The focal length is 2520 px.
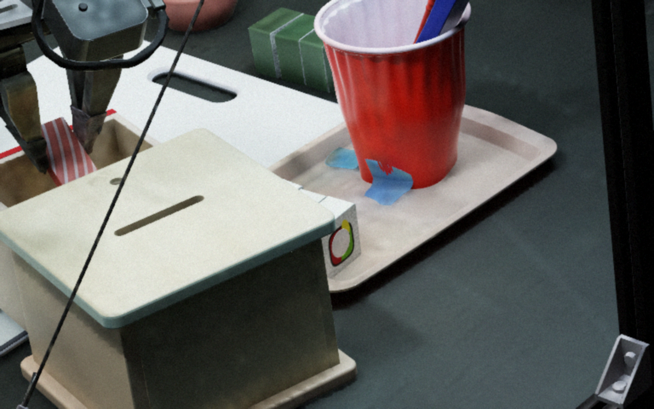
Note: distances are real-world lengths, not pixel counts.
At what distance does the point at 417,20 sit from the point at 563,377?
319mm

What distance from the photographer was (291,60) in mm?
1795

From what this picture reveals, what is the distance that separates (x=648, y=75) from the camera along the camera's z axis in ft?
4.348

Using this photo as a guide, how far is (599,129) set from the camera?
5.565 feet

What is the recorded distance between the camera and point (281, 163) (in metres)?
1.684

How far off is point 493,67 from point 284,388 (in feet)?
1.357

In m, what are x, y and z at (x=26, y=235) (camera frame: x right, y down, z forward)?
(-0.172, 0.018, 1.449)

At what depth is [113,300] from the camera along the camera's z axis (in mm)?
1376

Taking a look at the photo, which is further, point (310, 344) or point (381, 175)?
point (381, 175)

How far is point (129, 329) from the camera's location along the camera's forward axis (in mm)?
1380

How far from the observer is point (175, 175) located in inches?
58.52

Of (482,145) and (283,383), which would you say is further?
(482,145)

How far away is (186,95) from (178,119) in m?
0.036

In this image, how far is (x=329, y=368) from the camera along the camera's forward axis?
1.474m

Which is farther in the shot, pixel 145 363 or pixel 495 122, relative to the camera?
pixel 495 122

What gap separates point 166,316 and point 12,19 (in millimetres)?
199

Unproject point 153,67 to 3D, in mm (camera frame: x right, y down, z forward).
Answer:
(-127, -100, 1842)
